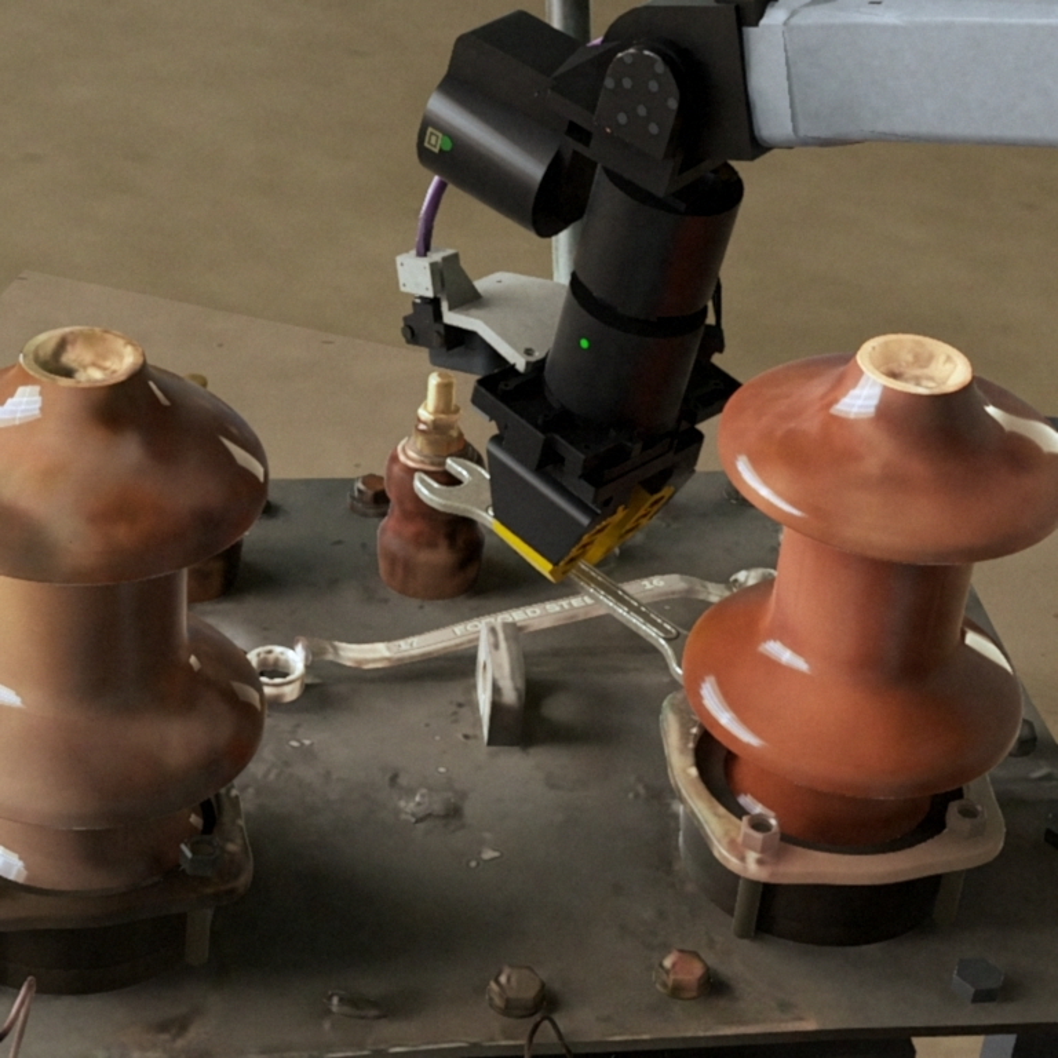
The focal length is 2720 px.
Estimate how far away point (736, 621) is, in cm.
107.5
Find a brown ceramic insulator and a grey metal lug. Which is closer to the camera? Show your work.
Brown ceramic insulator: pixel (864, 677), depth ≈ 103.2 cm
Grey metal lug: pixel (502, 679), depth ≈ 116.1 cm
Comparison: 103.2 < 116.1
Closer to the camera: brown ceramic insulator
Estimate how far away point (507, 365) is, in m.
1.10
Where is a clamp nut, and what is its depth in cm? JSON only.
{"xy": [752, 836], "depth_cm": 105.3}
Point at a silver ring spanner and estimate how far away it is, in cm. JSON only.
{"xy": [431, 648], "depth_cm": 120.8}
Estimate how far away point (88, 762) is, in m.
0.96
